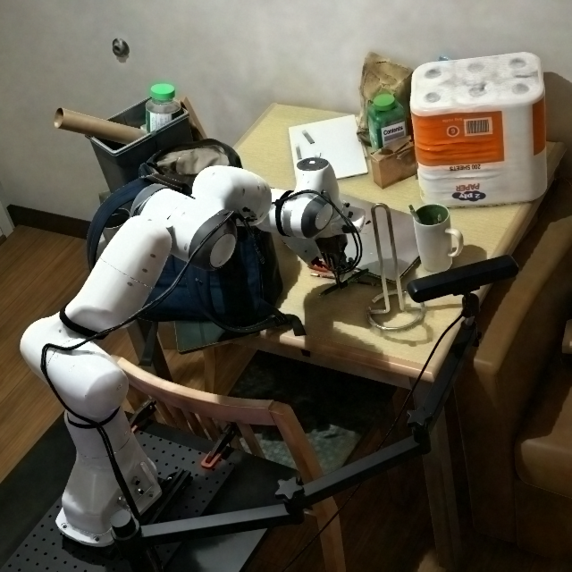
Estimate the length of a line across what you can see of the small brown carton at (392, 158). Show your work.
Physical size ~ 10.2 cm
Edges: (386, 145), (402, 180)
Size in the image = sqrt((402 - 386)**2 + (180 - 145)**2) = 38 px
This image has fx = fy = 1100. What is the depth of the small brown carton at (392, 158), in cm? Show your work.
Depth = focal length * physical size / size in the image = 1100 * 10.2 / 38 = 295.3 cm
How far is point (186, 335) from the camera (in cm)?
257.7
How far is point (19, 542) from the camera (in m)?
2.20
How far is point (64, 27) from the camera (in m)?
3.55
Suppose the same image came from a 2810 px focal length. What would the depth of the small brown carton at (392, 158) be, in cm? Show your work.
Depth = focal length * physical size / size in the image = 2810 * 10.2 / 38 = 754.3 cm
